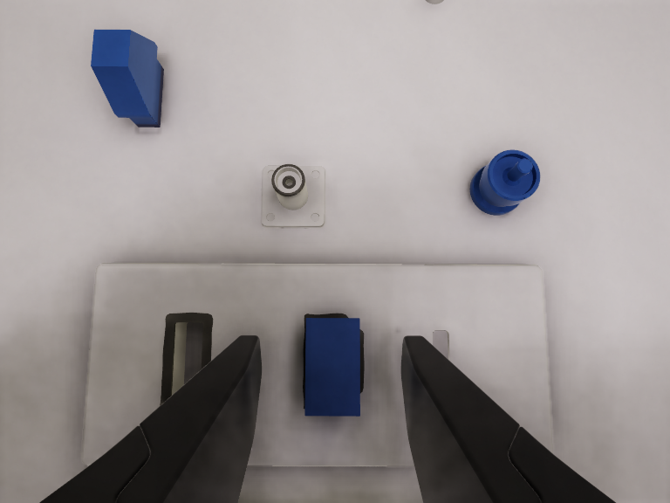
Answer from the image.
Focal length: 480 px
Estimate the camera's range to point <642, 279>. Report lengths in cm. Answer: 13.4 cm
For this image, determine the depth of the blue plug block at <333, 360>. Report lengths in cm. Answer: 10.7 cm
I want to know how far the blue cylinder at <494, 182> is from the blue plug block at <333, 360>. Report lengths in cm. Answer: 6.0 cm
